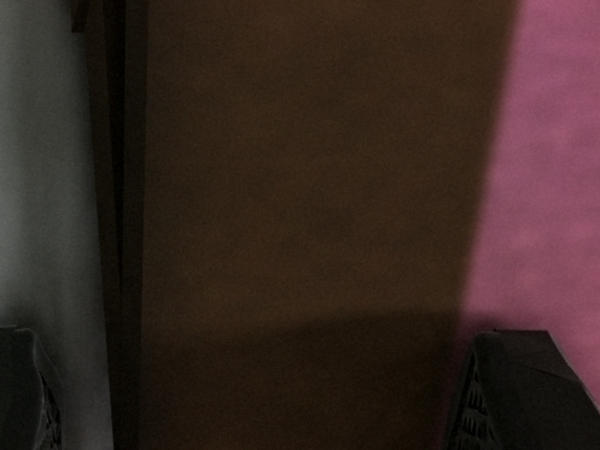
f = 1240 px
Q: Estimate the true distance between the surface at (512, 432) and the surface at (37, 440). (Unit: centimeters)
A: 3.0
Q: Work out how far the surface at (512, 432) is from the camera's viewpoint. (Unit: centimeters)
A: 7.8
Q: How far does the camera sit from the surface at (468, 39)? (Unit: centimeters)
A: 7.9
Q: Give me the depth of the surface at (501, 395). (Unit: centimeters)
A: 8.1
